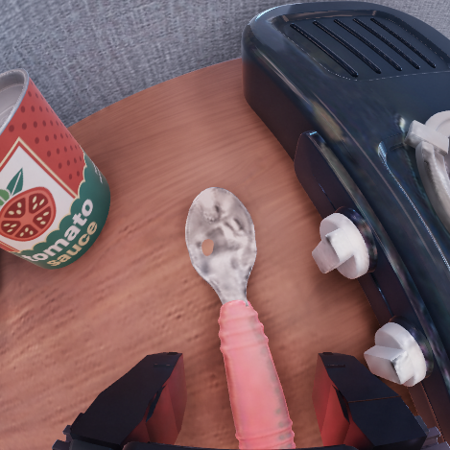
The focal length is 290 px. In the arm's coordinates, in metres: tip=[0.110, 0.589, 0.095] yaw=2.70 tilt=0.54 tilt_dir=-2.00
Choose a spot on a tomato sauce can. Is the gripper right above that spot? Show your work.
Tomato sauce can: at (54, 219)
Spot straight below the gripper: (250, 374)
Error right in the image ≈ -0.082 m
Error up in the image ≈ 0.056 m
Image right, in the arm's axes = (cos(yaw), sin(yaw)) = (cos(2.70), sin(2.70)) = (-0.904, 0.427)
Image up, in the arm's axes = (-sin(yaw), cos(yaw)) = (-0.427, -0.904)
Move = error right × image right + error up × image up = -0.082 × (-0.904, 0.427) + 0.056 × (-0.427, -0.904) = (0.050, -0.086) m
New position = tip + move = (0.110, 0.589) + (0.050, -0.086) = (0.160, 0.503) m
Length of the move = √(0.050² + (-0.086)²) = 0.099 m
Lined up (within 0.02 m)? 0.099 ≥ 0.02, so no
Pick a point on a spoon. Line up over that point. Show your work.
Spoon: at (224, 213)
Spot straight below the gripper: (250, 374)
Error right in the image ≈ -0.012 m
Error up in the image ≈ 0.071 m
Image right, in the arm's axes = (cos(yaw), sin(yaw)) = (cos(2.70), sin(2.70)) = (-0.904, 0.427)
Image up, in the arm's axes = (-sin(yaw), cos(yaw)) = (-0.427, -0.904)
Move = error right × image right + error up × image up = -0.012 × (-0.904, 0.427) + 0.071 × (-0.427, -0.904) = (-0.019, -0.069) m
New position = tip + move = (0.110, 0.589) + (-0.019, -0.069) = (0.091, 0.520) m
Length of the move = √((-0.019)² + (-0.069)²) = 0.072 m
Lined up already (within 0.02 m)? 0.072 ≥ 0.02, so no
